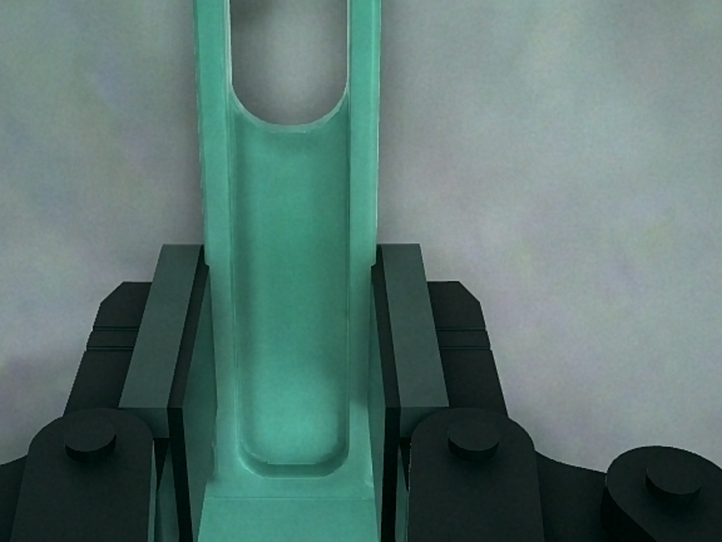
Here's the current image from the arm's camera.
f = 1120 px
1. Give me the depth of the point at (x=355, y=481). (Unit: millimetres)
The depth is 158 millimetres.
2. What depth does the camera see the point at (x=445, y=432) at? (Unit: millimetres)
The point at (x=445, y=432) sits about 111 millimetres away.
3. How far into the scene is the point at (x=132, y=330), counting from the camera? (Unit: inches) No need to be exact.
It's about 5 inches away.
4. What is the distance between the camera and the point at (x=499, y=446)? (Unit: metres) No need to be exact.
It's roughly 0.11 metres from the lens.
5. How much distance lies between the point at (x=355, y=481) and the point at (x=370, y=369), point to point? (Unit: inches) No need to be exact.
Looks like 1 inch.
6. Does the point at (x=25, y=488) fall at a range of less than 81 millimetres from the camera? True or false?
false
